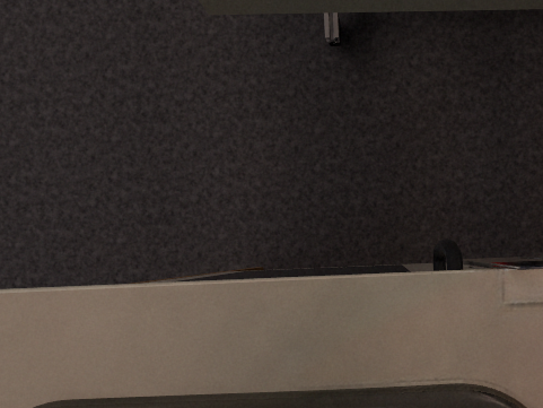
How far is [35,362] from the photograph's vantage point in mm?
247

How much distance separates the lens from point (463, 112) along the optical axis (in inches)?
32.95

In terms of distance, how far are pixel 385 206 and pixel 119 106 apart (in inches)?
17.57

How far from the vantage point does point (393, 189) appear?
849mm

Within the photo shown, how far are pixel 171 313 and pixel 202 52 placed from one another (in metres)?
0.75

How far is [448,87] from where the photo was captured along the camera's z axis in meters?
0.84

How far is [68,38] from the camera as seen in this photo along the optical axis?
0.98m

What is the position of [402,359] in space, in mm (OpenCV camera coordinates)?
(54, 64, 215)

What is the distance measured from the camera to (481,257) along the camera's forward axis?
811 mm

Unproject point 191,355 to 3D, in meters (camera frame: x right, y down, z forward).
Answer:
(-0.031, 0.063, 0.233)

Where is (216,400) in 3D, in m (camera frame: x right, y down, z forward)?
(-0.021, 0.080, 0.225)

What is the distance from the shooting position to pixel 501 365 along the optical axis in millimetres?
206

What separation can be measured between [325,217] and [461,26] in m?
0.37

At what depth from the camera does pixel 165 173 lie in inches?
36.47

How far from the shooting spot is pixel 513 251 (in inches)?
31.56

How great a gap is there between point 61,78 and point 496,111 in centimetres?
68.4
